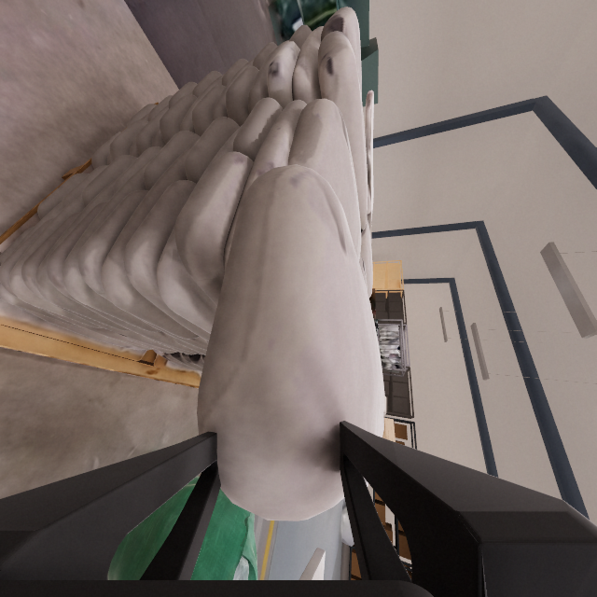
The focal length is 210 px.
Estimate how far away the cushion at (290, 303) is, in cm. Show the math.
Real size ≈ 17.7 cm
Opposite edges: (290, 165), (290, 520)
Apparent size = 520 − 165 = 355 px
Depth = focal length × real size ÷ apparent size = 210 × 17.7 ÷ 355 = 10.5 cm
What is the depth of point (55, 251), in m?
0.35
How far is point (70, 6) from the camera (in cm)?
69.8
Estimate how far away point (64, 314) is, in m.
0.47
